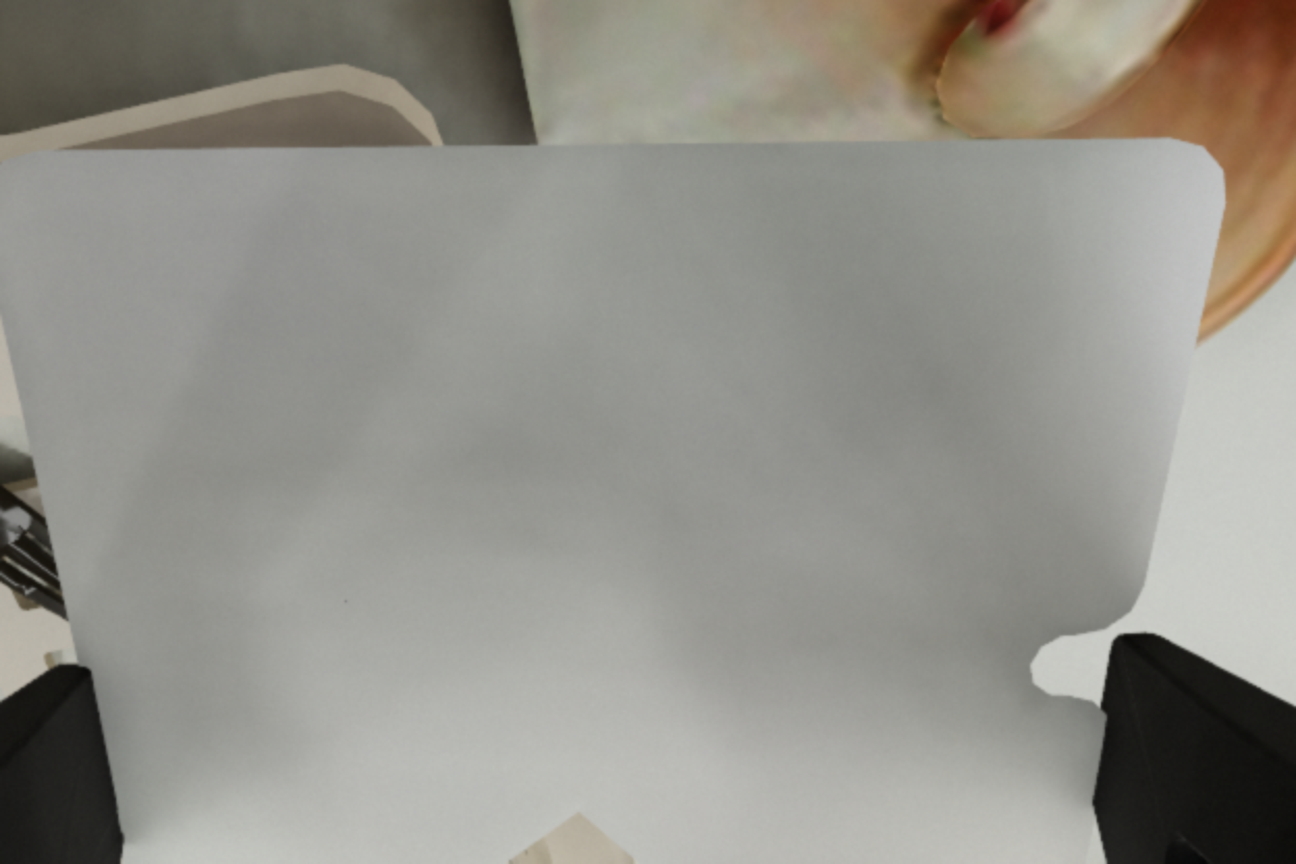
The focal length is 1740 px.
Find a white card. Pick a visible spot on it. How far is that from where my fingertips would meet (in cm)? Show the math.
Where the fingertips would meet: at (611, 719), depth ≈ 12.3 cm
White card: at (717, 374), depth ≈ 10.7 cm
Forward = object depth - fingertip depth = 10.7 - 12.3 = -1.6 cm
Right of the fingertips ≈ 0.7 cm
Down from the fingertips ≈ -2.4 cm
Distance = √(forward² + right² + down²) = √((-1.6)² + 0.7² + (-2.4)²) = 3.0 cm
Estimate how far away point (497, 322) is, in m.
0.10
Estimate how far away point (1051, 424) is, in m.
0.11
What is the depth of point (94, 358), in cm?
10.4
